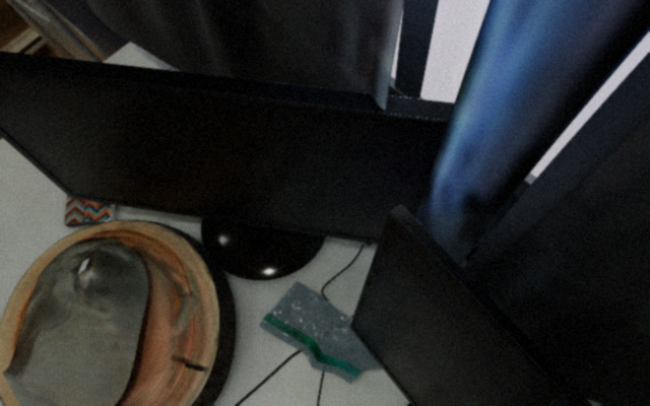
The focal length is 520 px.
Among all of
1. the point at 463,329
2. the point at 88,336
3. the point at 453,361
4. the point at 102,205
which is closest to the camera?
the point at 463,329

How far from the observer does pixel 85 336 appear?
2.347ft

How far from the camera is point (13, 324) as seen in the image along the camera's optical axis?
78.2cm

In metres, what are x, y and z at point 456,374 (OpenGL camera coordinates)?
(0.129, -0.168, -0.516)

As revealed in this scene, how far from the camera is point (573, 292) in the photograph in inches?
20.39

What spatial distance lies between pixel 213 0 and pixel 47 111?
22.0 centimetres

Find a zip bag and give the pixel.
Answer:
(329, 338)

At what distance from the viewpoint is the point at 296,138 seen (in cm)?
53.6

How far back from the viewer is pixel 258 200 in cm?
70.0

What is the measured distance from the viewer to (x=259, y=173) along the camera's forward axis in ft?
2.046

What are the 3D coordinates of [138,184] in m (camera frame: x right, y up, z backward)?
(-0.257, 0.026, -0.723)

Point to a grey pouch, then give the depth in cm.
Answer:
(111,280), 75.0 cm

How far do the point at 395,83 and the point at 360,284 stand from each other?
351 millimetres

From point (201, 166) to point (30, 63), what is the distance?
0.207 meters

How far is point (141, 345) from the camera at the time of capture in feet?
2.488

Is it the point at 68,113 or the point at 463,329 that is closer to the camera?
the point at 463,329

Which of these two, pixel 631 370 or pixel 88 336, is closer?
pixel 631 370

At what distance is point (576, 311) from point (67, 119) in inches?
23.37

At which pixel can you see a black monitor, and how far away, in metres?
(466, 335), 0.451 metres

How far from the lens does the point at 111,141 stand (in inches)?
24.33
